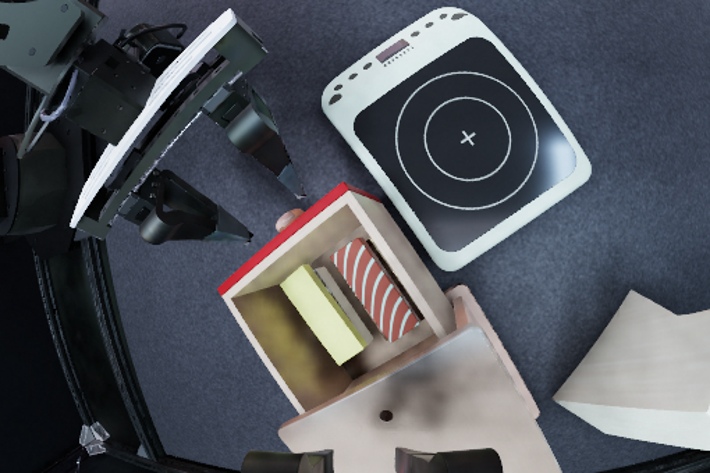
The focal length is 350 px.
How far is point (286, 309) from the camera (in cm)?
27.8
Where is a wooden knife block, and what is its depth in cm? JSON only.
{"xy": [661, 402], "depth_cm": 14.7}
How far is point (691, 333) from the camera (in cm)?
14.7
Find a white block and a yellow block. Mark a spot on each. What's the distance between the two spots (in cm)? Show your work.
White block: pixel (330, 283), depth ≈ 28.0 cm
Yellow block: pixel (316, 308), depth ≈ 26.2 cm
Gap in the image plane ≈ 2.1 cm
Depth gap = 28.0 - 26.2 = 1.8 cm
Distance = √(gap in the image plane² + depth gap²) = √(2.1² + 1.8²) = 2.8 cm
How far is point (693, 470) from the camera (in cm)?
22.6
